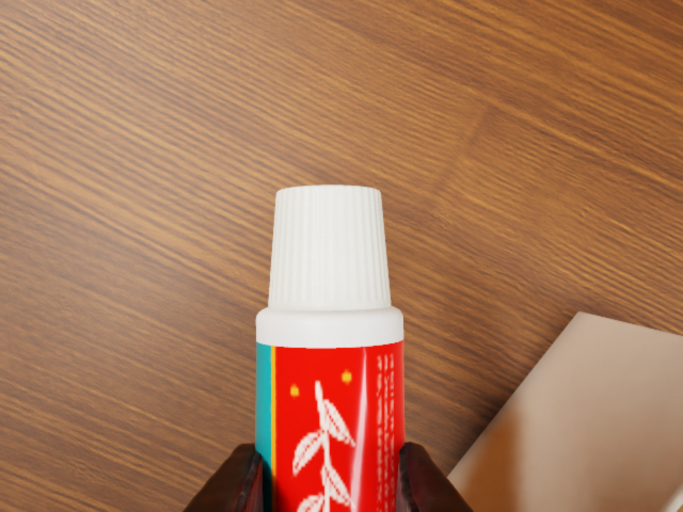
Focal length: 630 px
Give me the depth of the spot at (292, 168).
220 mm
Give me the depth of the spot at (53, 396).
219 mm
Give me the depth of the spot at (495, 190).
223 mm
